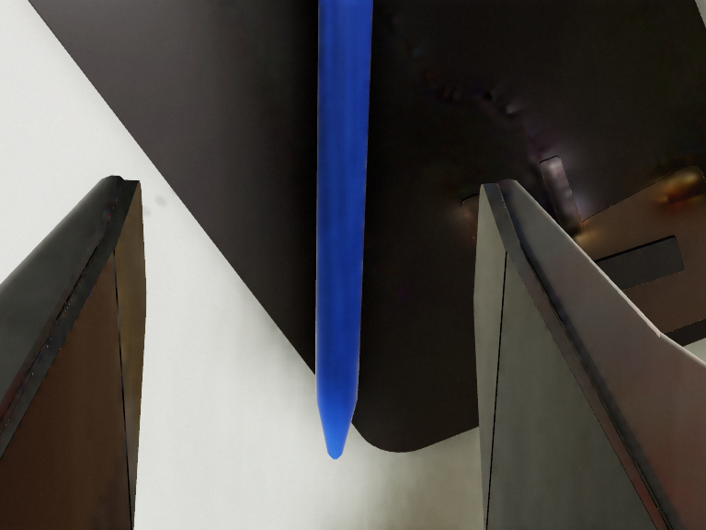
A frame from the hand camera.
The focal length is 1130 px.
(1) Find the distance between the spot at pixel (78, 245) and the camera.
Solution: 7.6 cm
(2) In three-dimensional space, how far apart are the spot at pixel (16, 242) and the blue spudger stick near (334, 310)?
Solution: 4.5 cm
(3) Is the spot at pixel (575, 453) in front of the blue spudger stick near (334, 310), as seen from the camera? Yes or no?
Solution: Yes
